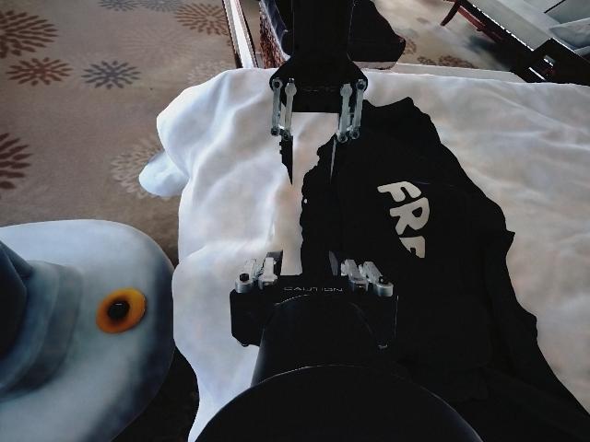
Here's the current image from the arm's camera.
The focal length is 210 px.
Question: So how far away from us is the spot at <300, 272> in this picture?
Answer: 26.3 centimeters

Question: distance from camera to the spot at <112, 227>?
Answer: 58.2 centimeters

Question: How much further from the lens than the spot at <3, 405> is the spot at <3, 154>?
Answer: 51.2 centimeters

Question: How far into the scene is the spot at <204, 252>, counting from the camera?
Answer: 25.3 centimeters

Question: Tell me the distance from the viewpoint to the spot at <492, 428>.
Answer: 20.4 centimeters

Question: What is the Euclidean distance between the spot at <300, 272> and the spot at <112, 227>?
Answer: 59.9 centimeters

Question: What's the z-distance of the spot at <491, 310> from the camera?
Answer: 26.7 centimeters

